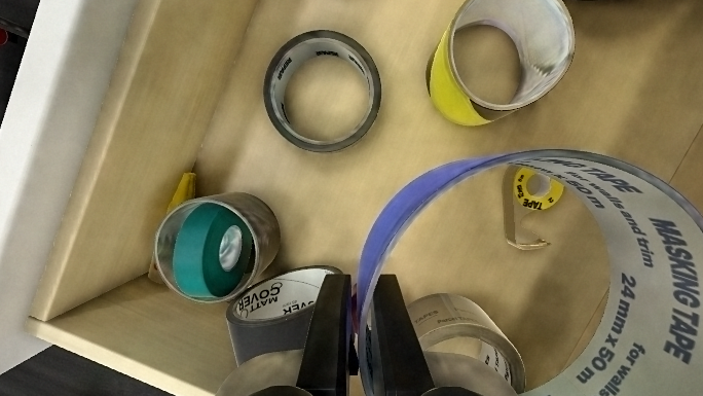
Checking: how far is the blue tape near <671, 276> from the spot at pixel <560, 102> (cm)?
21.0 centimetres

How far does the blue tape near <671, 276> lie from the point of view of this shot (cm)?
6.0 centimetres

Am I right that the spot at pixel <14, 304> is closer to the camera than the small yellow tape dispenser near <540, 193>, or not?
Yes

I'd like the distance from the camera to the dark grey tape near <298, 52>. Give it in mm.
193 millimetres

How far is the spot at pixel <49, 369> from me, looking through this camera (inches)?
43.3 inches

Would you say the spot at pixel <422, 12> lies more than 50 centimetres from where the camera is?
No

